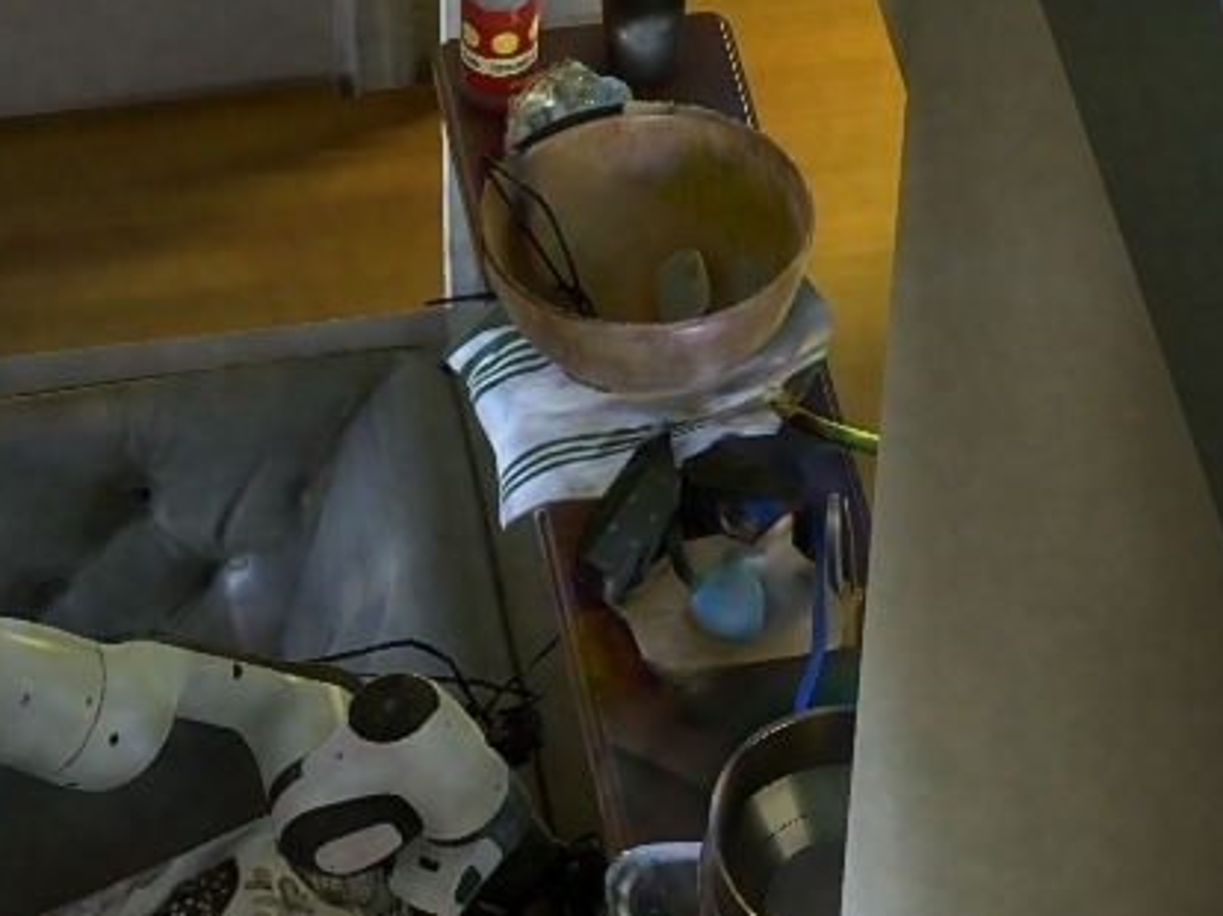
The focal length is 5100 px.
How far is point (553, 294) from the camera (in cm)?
418.9
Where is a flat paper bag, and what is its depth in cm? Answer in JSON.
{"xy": [651, 601], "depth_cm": 399.8}
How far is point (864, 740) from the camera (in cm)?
320.0
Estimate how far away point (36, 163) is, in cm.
586.5
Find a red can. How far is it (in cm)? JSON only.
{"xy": [485, 54], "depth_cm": 431.4}
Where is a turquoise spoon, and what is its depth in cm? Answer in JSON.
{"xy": [728, 610], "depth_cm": 397.6}
